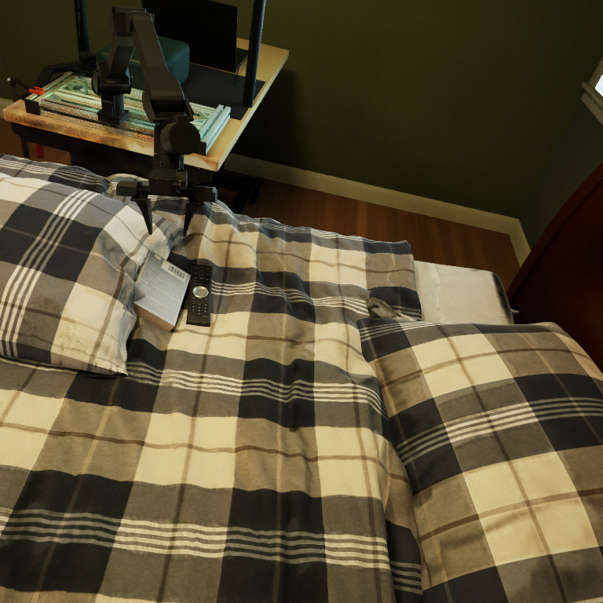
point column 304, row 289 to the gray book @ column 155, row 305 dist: 0.36 meters
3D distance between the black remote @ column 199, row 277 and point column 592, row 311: 0.94 meters
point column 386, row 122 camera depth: 2.62 meters
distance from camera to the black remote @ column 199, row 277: 1.19 meters
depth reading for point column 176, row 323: 1.09 meters
